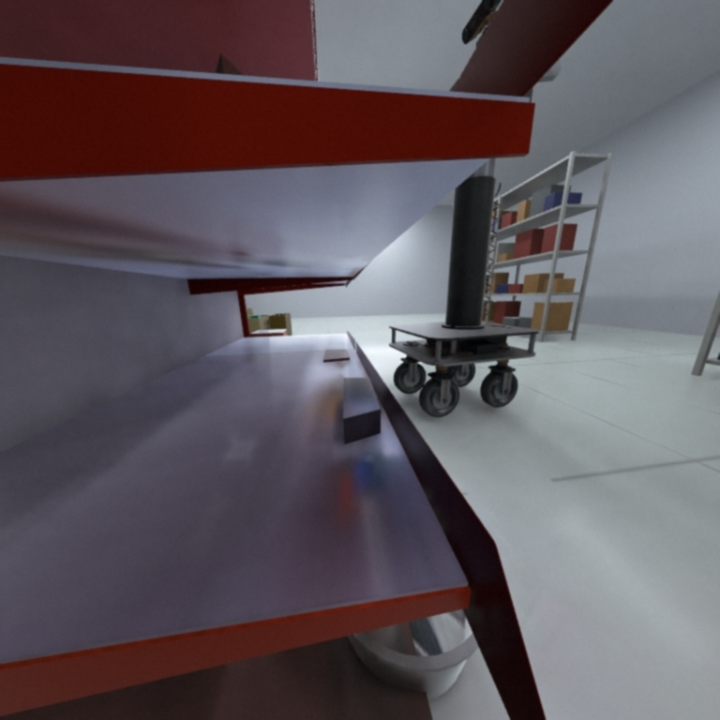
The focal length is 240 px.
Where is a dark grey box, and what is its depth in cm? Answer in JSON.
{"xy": [359, 398], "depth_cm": 44.0}
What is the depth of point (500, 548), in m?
0.53
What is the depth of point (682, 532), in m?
0.56
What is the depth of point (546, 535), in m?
0.56
